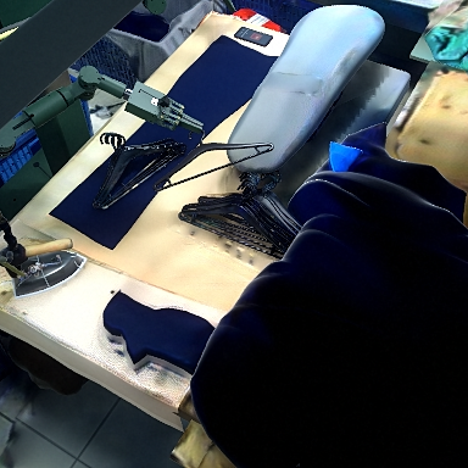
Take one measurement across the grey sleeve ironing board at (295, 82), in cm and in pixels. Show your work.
Physical span ~ 27.7 cm
Edges: (271, 66), (333, 109)
Apparent span = sqrt((333 - 271)**2 + (109 - 66)**2) = 75 px
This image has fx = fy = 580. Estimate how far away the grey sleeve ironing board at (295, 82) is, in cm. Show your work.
Depth = focal length * physical span / apparent span = 580 * 27.7 / 75 = 214.2 cm
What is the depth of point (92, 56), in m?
3.309
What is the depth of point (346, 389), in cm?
138.3
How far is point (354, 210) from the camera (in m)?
1.687
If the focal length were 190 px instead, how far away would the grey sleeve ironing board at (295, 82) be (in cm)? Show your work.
Depth = focal length * physical span / apparent span = 190 * 27.7 / 75 = 70.2 cm
